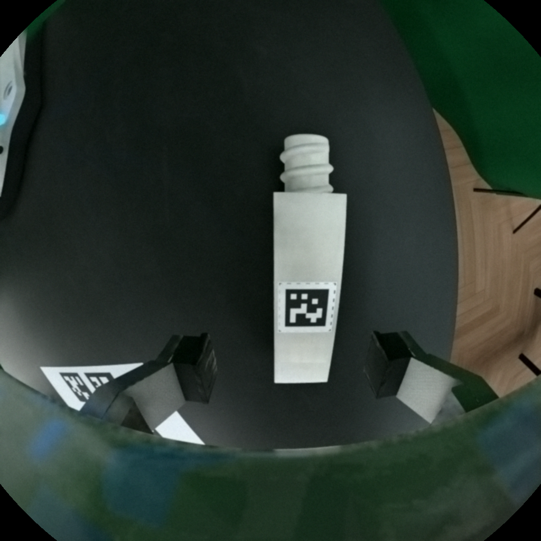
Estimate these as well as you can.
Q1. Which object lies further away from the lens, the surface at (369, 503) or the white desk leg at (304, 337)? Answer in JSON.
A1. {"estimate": "white desk leg at (304, 337)"}

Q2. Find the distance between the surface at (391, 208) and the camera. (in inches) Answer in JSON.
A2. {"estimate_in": 4.7}

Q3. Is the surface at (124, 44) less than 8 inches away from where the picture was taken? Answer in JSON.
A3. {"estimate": true}

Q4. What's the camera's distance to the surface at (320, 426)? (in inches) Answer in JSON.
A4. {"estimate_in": 7.1}

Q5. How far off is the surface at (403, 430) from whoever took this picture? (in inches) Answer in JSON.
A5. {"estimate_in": 7.3}

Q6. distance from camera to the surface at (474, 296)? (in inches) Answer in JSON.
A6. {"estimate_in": 36.0}

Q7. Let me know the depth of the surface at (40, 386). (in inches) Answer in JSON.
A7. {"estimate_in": 8.1}

